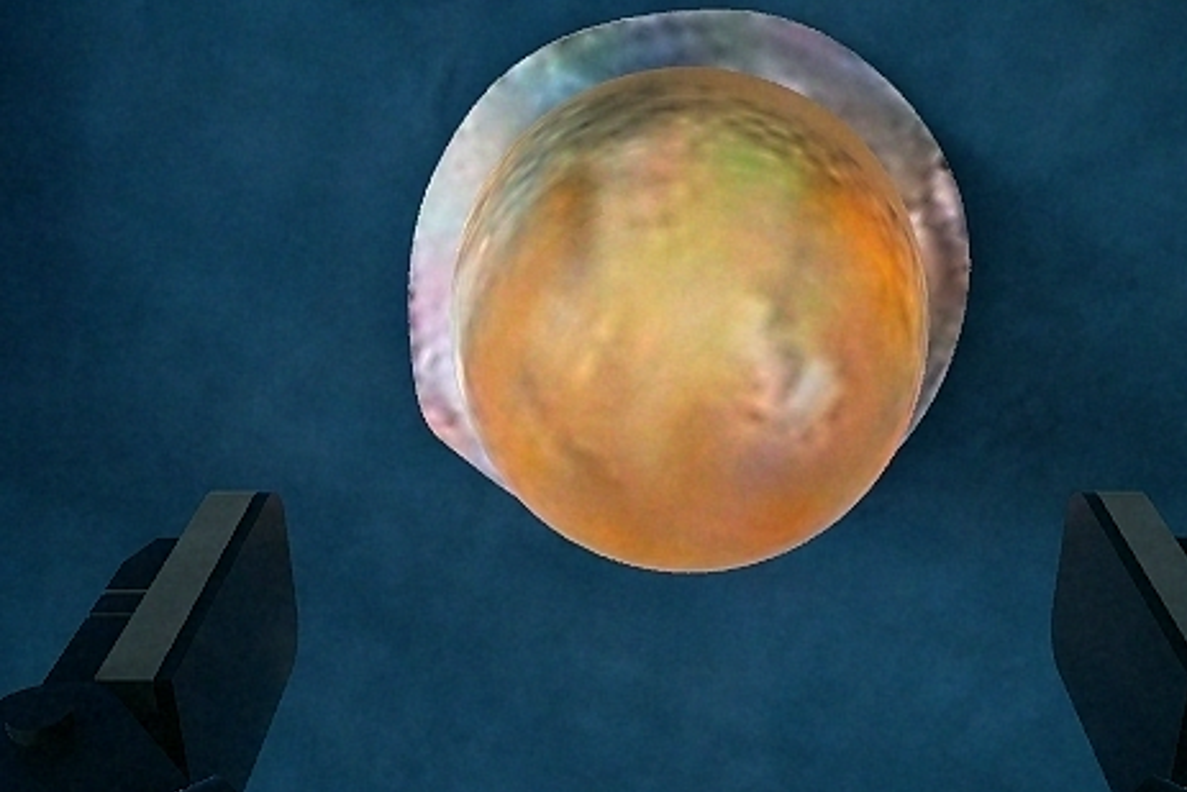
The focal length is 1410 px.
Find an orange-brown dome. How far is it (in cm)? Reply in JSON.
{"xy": [706, 357], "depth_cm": 18.5}
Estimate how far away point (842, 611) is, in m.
0.258
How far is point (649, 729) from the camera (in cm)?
27.0
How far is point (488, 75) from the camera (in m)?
0.217
